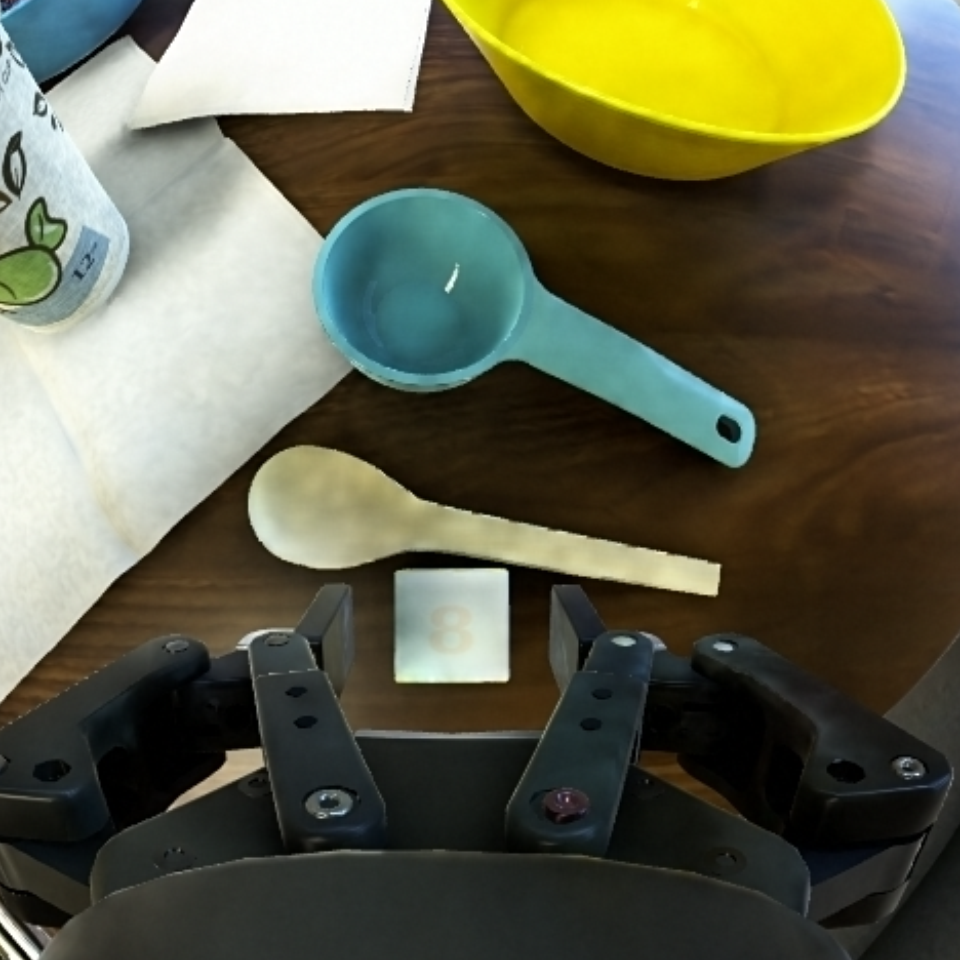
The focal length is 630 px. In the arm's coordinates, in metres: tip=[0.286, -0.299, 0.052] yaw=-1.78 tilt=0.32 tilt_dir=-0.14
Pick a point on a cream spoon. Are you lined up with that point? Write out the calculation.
Cream spoon: pixel (288, 505)
Going straight down, the gripper lands at: (455, 614)
Error right in the picture ≈ -0.051 m
Error up in the picture ≈ 0.032 m
Picture right, in the arm's axes = (cos(yaw), sin(yaw)) = (cos(-1.78), sin(-1.78)) = (-0.208, -0.978)
Picture up, in the arm's axes = (-sin(yaw), cos(yaw)) = (0.978, -0.208)
Move = error right × picture right + error up × picture up = -0.051 × (-0.208, -0.978) + 0.032 × (0.978, -0.208) = (0.042, 0.043) m
New position = tip + move = (0.286, -0.299) + (0.042, 0.043) = (0.328, -0.256) m
Length of the move = √(0.042² + 0.043²) = 0.060 m
Lined up (within 0.02 m)? 0.060 ≥ 0.02, so no
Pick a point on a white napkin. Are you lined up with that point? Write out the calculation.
White napkin: pixel (329, 13)
Going straight down, the gripper lands at: (455, 614)
Error right in the picture ≈ -0.057 m
Error up in the picture ≈ 0.254 m
Picture right, in the arm's axes = (cos(yaw), sin(yaw)) = (cos(-1.78), sin(-1.78)) = (-0.208, -0.978)
Picture up, in the arm's axes = (-sin(yaw), cos(yaw)) = (0.978, -0.208)
Move = error right × picture right + error up × picture up = -0.057 × (-0.208, -0.978) + 0.254 × (0.978, -0.208) = (0.260, 0.003) m
New position = tip + move = (0.286, -0.299) + (0.260, 0.003) = (0.546, -0.296) m
Length of the move = √(0.260² + 0.003²) = 0.260 m
Lined up (within 0.02 m)? 0.260 ≥ 0.02, so no
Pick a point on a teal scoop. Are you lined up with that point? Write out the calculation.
Teal scoop: pixel (380, 286)
Going straight down, the gripper lands at: (455, 614)
Error right in the picture ≈ -0.024 m
Error up in the picture ≈ 0.103 m
Picture right, in the arm's axes = (cos(yaw), sin(yaw)) = (cos(-1.78), sin(-1.78)) = (-0.208, -0.978)
Picture up, in the arm's axes = (-sin(yaw), cos(yaw)) = (0.978, -0.208)
Move = error right × picture right + error up × picture up = -0.024 × (-0.208, -0.978) + 0.103 × (0.978, -0.208) = (0.106, 0.002) m
New position = tip + move = (0.286, -0.299) + (0.106, 0.002) = (0.392, -0.297) m
Length of the move = √(0.106² + 0.002²) = 0.106 m
Lined up (within 0.02 m)? 0.106 ≥ 0.02, so no
